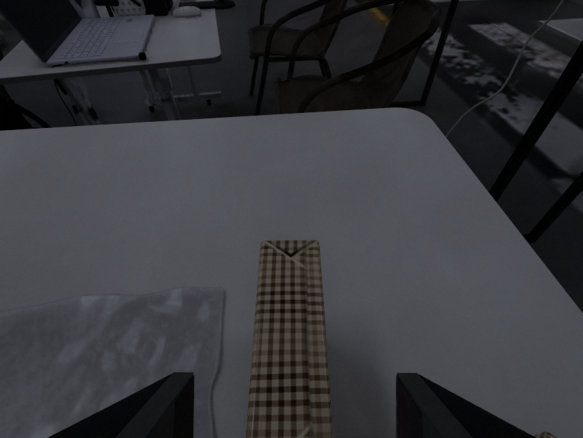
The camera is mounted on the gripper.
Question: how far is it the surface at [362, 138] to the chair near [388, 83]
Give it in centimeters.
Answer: 92.4 centimeters

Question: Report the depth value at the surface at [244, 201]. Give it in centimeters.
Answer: 33.6 centimeters

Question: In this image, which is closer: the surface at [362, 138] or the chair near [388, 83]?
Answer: the surface at [362, 138]

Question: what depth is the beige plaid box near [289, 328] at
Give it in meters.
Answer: 0.129 meters

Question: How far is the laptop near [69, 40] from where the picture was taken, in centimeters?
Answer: 93.4 centimeters

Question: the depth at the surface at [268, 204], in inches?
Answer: 13.1 inches

